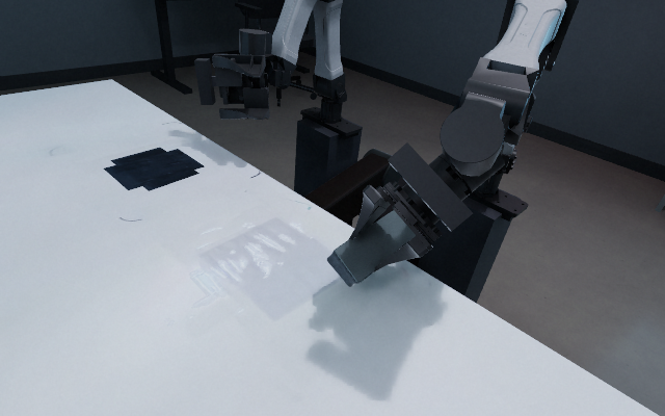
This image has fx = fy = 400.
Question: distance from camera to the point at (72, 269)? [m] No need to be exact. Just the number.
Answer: 0.54

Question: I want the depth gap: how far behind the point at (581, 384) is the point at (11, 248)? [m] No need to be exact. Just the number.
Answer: 0.09

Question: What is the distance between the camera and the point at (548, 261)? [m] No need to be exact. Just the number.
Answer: 1.88

